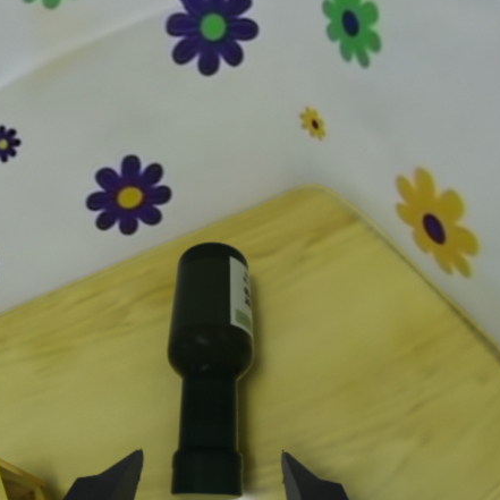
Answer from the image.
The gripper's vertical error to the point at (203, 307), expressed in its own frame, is 2 in up.
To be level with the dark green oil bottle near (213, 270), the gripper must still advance 3 in.
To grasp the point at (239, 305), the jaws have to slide right.
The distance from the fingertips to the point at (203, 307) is 3 in.
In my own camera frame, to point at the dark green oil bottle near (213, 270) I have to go up.
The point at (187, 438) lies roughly 1 in from the fingertips.
